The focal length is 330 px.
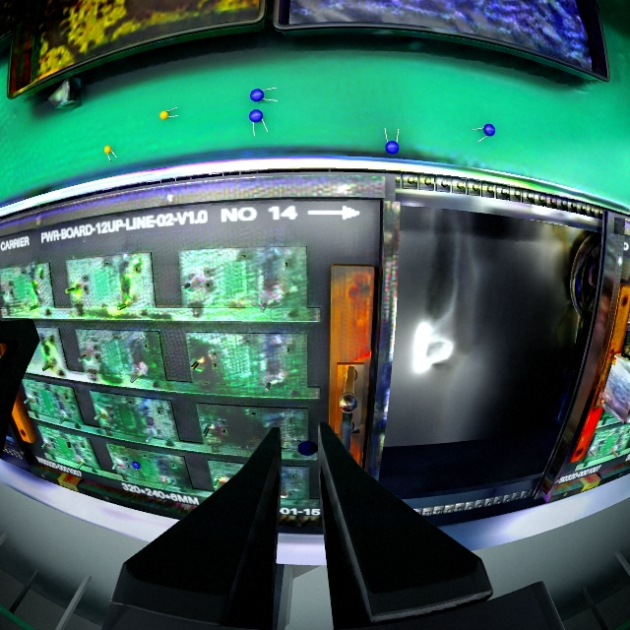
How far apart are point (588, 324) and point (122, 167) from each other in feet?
1.462

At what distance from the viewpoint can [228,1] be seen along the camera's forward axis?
0.103 meters

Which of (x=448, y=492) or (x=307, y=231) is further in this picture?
(x=448, y=492)

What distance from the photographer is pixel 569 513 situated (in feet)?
0.676

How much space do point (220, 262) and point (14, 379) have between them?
0.429 ft

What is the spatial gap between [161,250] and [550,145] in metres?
0.226

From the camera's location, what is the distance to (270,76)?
127 mm

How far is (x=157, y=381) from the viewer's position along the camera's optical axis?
0.178 m

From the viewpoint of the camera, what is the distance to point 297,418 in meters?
0.182

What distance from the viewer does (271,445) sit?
0.297 feet

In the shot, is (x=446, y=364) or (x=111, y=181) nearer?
(x=111, y=181)

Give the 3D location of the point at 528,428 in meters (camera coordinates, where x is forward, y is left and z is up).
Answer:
(0.312, -0.252, -0.135)

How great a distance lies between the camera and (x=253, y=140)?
14.3cm

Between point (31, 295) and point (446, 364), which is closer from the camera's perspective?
point (31, 295)

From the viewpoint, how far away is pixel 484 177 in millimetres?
144

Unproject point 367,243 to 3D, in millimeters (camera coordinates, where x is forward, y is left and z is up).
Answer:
(156, -26, 35)

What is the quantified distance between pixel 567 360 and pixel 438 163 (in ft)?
0.970
